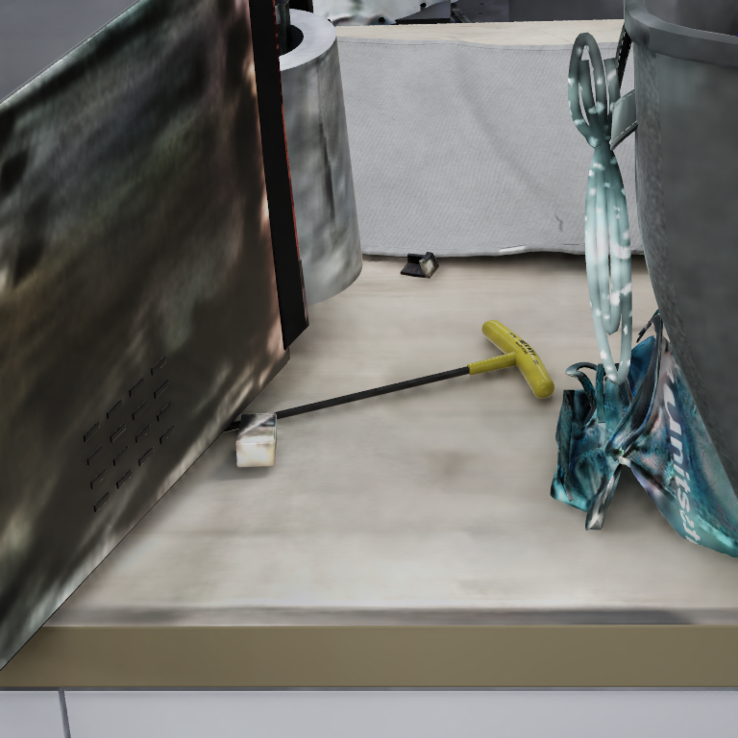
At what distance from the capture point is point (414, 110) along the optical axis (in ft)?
5.54

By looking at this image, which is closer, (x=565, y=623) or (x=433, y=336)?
(x=565, y=623)

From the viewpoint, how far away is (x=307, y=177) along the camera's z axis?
133.9 cm

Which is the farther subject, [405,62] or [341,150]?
[405,62]

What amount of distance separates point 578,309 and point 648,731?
0.33 m

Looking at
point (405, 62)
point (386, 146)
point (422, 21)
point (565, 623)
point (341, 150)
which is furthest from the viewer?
point (422, 21)

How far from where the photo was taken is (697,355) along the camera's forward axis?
1.05m

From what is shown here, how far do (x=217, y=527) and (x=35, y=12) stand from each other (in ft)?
0.96

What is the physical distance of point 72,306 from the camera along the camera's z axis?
109.9 centimetres

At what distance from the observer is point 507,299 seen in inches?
56.35

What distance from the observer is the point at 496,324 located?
1.38m

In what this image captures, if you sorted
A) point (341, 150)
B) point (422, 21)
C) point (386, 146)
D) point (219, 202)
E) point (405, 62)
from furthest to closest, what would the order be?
point (422, 21), point (405, 62), point (386, 146), point (341, 150), point (219, 202)

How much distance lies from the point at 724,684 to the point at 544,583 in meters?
0.10

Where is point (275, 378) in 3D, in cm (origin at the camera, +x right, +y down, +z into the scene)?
(-5.5, 0.5, 136.0)

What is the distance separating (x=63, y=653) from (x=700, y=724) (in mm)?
324

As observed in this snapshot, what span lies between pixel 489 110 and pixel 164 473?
0.56m

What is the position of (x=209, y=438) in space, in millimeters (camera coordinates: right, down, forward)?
(-87, 38, 1250)

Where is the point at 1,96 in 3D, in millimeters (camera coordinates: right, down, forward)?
(-164, -121, 1024)

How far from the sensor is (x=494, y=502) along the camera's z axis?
48.43 inches

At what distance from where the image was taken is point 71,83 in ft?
3.49

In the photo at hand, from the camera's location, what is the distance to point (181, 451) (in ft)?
4.01

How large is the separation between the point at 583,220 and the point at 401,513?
1.189ft
